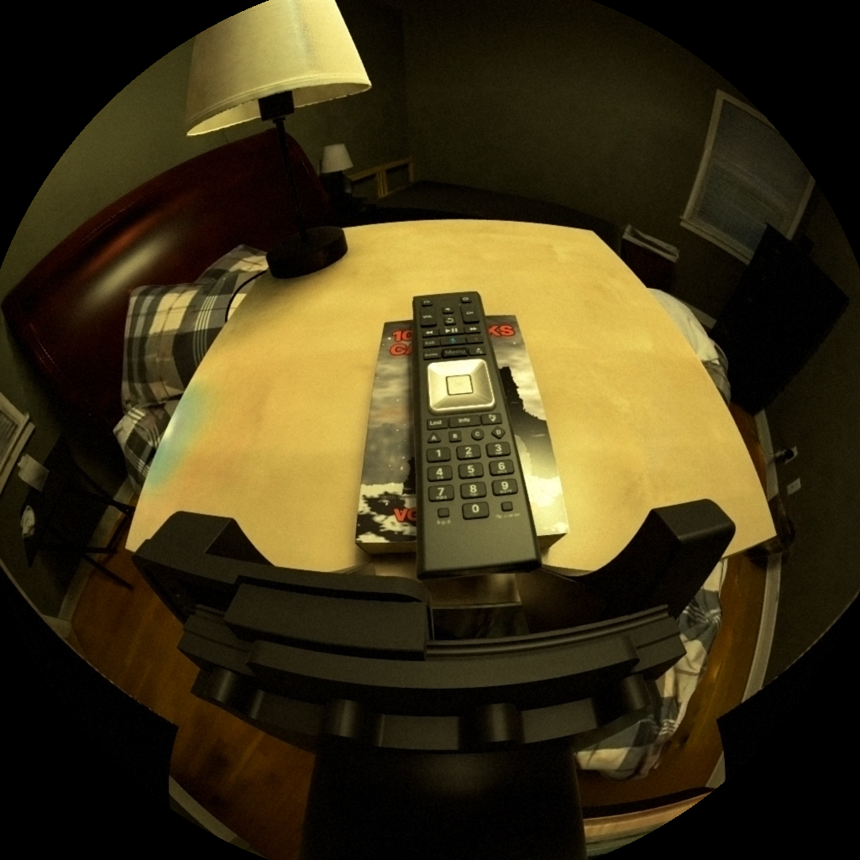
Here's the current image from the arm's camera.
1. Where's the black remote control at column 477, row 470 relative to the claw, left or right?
Right, as far as I can tell.
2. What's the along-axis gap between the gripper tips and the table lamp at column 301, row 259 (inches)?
I'd say 11.4 in.
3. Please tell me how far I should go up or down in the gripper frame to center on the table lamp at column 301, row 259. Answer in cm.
You'd move 18.1 cm up.
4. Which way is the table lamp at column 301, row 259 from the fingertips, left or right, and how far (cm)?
Maybe 18.1 cm left.
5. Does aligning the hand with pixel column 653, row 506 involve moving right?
Yes
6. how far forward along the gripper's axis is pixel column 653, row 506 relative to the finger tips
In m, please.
I'd say 0.030 m.
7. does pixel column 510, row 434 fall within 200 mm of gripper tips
Yes
